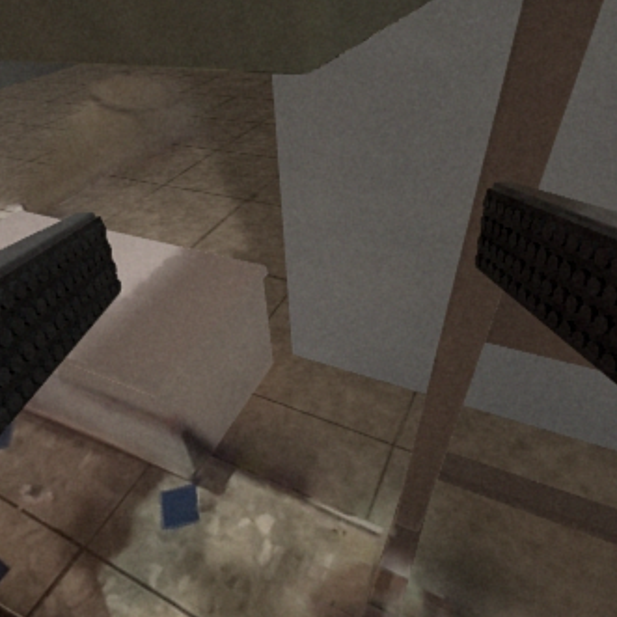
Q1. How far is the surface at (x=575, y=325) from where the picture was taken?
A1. Approx. 7.8 cm

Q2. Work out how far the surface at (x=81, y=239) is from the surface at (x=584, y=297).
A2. Approx. 9.8 cm

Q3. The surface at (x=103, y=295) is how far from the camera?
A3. Approx. 10.3 cm

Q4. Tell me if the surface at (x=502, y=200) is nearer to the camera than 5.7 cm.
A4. No

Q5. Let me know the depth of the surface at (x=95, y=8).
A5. Approx. 17.6 cm

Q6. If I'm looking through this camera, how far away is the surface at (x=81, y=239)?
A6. Approx. 9.4 cm

